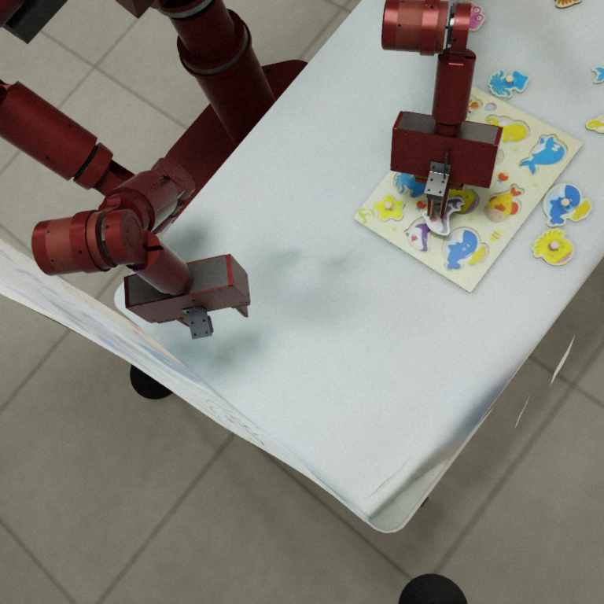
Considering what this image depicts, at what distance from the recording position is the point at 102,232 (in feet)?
2.316

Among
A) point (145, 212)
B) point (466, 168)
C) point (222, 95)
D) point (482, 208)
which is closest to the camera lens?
point (145, 212)

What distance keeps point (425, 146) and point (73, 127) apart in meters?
0.471

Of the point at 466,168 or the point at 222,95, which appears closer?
the point at 466,168

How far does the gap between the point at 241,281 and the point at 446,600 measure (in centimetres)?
106.7

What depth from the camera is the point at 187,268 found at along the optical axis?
0.836 metres

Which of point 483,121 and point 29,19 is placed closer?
point 29,19

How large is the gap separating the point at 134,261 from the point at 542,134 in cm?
69.5

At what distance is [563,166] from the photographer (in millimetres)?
1065

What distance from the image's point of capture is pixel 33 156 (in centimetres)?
92.3

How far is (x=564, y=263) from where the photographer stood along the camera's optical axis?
1.021 meters

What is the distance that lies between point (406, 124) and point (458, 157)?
0.083 metres

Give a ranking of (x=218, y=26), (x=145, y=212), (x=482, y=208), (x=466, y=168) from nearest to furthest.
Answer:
(x=145, y=212) → (x=466, y=168) → (x=482, y=208) → (x=218, y=26)

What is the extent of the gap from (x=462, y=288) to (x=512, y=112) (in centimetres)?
30.7

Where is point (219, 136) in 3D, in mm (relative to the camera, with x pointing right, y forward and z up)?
(-220, 1845, 438)

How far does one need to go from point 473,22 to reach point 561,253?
44.4cm

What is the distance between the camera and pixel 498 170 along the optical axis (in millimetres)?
1087

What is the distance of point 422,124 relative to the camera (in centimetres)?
94.5

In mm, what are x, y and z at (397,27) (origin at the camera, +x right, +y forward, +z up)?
(112, 817, 321)

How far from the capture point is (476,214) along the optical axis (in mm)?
1072

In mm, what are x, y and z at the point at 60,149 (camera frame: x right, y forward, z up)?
(-316, 912, 200)

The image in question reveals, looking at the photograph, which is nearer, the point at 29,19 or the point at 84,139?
the point at 29,19

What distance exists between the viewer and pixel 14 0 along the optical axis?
80.7 cm
